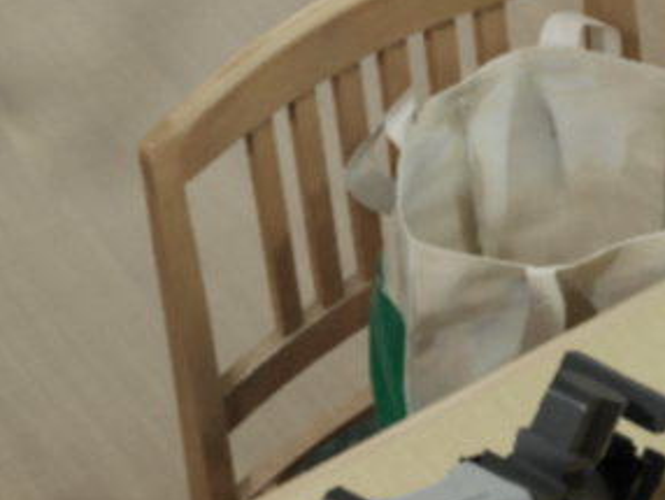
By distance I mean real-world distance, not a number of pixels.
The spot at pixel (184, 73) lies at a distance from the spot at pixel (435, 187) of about three feet.
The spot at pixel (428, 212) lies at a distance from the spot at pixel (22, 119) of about three feet.
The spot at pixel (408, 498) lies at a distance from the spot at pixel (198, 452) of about three feet.
